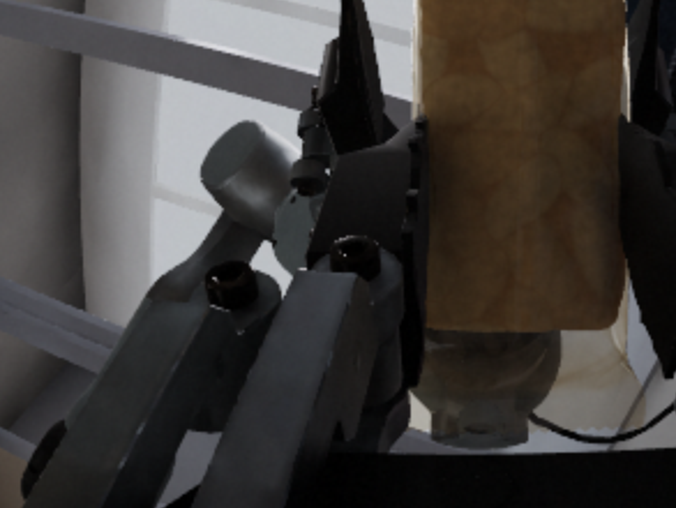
Input: How far is it from the beige snack bar at (x=497, y=100) over to point (x=397, y=354)?
Output: 5.4 cm.
Input: Tell me whether the beige snack bar at (x=497, y=100) is closer to the camera than point (x=372, y=423).
Output: Nope.
Input: how far away is point (x=402, y=111) from the camera in this shot
Output: 141.3 cm.
Input: Estimate depth: point (x=397, y=354).
Output: 7.7 cm.
Input: Identify the one closer to the camera: point (x=640, y=462) or point (x=430, y=446).
Output: Point (x=640, y=462).
Input: In this picture, how far from the camera is point (x=308, y=275)?
Output: 6.1 cm.
Input: Calculate the distance from point (x=430, y=446) to point (x=402, y=111).
Output: 95.2 cm.
